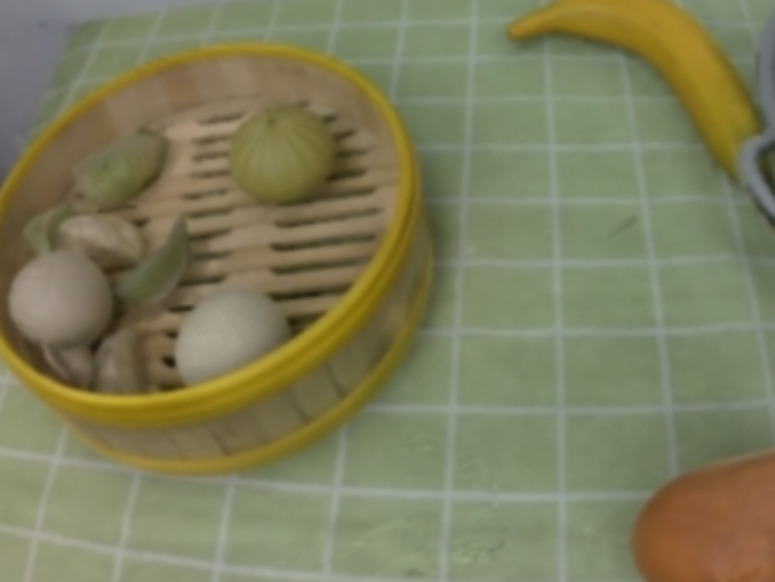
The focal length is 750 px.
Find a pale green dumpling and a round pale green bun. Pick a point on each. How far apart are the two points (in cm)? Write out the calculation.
Pale green dumpling: at (110, 169), depth ~ 36.5 cm
Round pale green bun: at (269, 148), depth ~ 34.1 cm
Difference across the image ~ 9.4 cm
Depth difference = 36.5 - 34.1 = 2.4 cm
Distance = sqrt(difference across the image**2 + depth difference**2) = sqrt(9.4**2 + 2.4**2) = 9.7 cm
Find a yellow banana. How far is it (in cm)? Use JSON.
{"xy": [594, 3], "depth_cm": 44.5}
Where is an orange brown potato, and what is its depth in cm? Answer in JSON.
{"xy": [713, 534], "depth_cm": 23.0}
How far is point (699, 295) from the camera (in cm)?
34.9
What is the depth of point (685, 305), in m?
0.346
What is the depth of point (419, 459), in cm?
31.2
